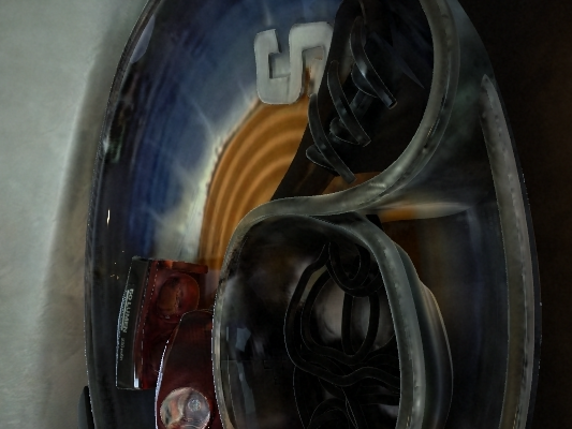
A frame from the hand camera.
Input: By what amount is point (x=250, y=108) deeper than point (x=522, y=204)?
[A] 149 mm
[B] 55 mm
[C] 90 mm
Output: [A]
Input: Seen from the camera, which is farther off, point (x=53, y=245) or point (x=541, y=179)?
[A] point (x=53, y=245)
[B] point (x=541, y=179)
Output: [A]
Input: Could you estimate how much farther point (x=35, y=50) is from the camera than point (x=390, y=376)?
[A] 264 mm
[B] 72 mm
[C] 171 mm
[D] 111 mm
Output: [C]
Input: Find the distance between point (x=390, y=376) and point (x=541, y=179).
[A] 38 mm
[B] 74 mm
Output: [B]
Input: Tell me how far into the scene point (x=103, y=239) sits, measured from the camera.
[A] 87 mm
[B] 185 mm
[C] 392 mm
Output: [C]
